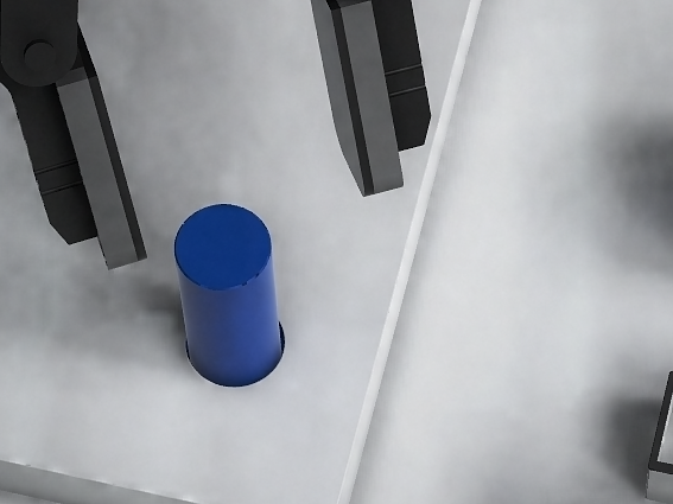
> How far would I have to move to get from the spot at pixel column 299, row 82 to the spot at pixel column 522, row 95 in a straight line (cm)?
about 4.3 cm
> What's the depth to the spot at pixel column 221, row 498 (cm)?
about 61.4 cm
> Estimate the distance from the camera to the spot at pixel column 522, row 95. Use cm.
about 66.3 cm
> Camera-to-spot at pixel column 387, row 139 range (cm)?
about 58.7 cm
